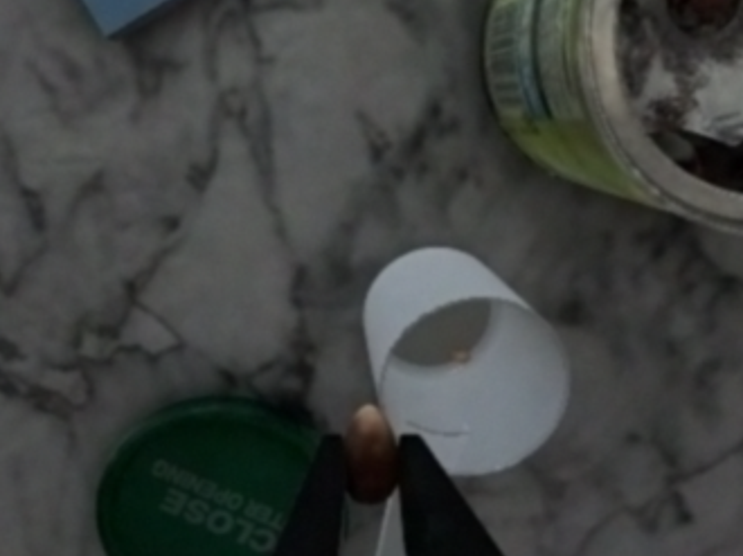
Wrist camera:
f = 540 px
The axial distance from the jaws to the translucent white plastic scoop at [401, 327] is 23 mm.
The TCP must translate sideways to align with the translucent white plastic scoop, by 9 mm right.
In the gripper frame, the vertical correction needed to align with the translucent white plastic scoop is 14 mm up.
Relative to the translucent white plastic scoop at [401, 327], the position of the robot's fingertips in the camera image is lower.
